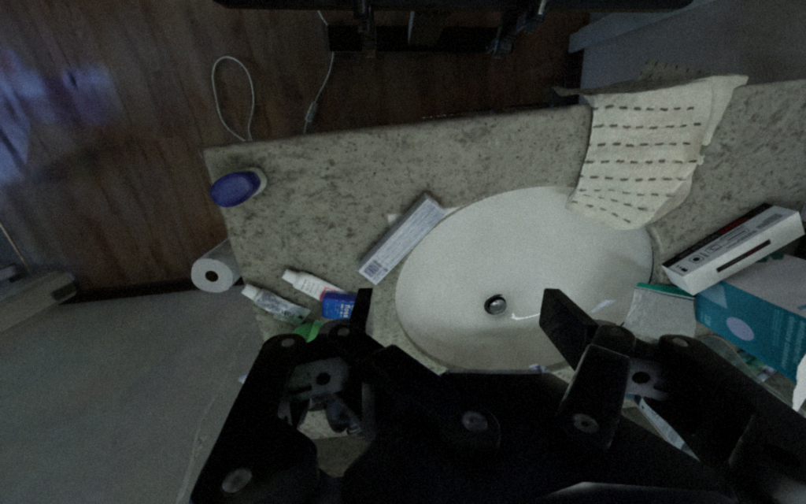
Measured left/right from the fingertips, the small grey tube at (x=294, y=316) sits twenty centimetres left.
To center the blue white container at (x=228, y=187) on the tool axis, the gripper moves twenty-three centimetres left and three centimetres up.
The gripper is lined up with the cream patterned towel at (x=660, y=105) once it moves thirty centimetres right and thirteen centimetres up.
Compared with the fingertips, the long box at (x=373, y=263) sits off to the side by seven centimetres left.
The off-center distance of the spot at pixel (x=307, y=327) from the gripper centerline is seventeen centimetres left.
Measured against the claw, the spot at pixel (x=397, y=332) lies left.
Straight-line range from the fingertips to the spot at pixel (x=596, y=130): thirty-six centimetres.
